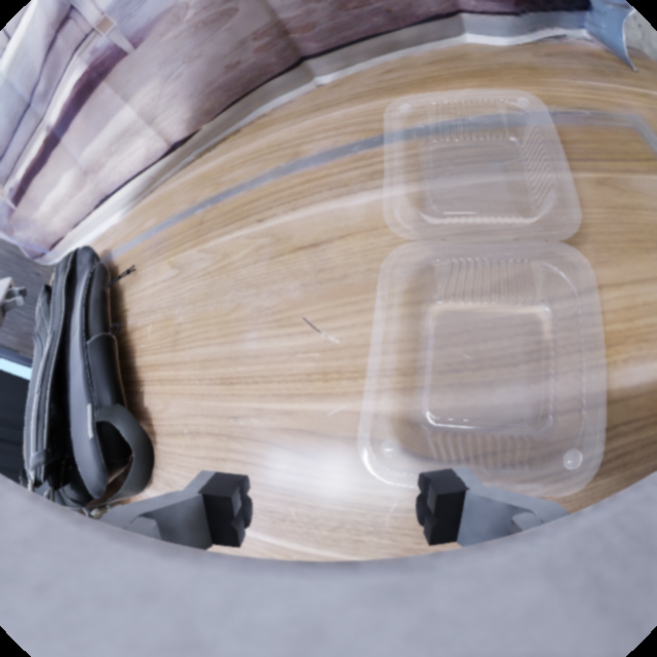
Question: Is the fingertip distance to the black backpack at column 97, row 436 shorter than 100 millimetres?
Answer: nope

Question: Which is nearer the gripper, pixel column 207, row 452 or the clear clamshell container at column 435, row 387?
Answer: clear clamshell container at column 435, row 387

Question: Tell me the gap between the fingertips and pixel column 254, row 318. Measure in mm. Digits only.
Answer: 192

Question: Pixel column 588, row 242, left or right of the fingertips, and how much? Measure in mm.
Answer: 188 to the right

